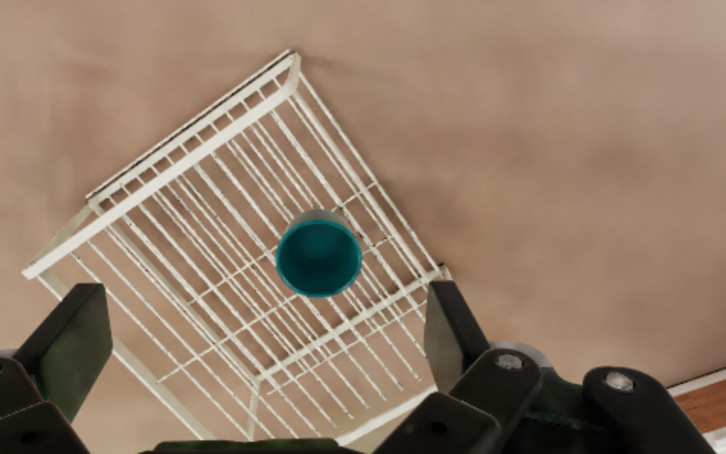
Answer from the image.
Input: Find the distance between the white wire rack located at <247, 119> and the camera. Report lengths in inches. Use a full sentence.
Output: Relative to the camera, the white wire rack located at <247, 119> sits at a depth of 15.8 inches.
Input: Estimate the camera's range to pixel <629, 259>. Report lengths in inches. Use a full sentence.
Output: In camera coordinates, pixel <629, 259> has a depth of 26.8 inches.
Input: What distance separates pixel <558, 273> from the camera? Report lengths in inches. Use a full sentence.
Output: Pixel <558, 273> sits 26.8 inches from the camera.
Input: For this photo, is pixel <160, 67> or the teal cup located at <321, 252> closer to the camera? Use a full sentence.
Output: Of pixel <160, 67> and the teal cup located at <321, 252>, the lower depth value goes to the teal cup located at <321, 252>.
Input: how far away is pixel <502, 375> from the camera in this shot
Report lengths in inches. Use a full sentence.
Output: Along the camera's viewing axis, pixel <502, 375> is 4.3 inches out.
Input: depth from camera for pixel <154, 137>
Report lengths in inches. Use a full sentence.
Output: The range from the camera to pixel <154, 137> is 22.6 inches.
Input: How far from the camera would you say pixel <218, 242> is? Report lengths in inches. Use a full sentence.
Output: In this image, the depth of pixel <218, 242> is roughly 24.8 inches.
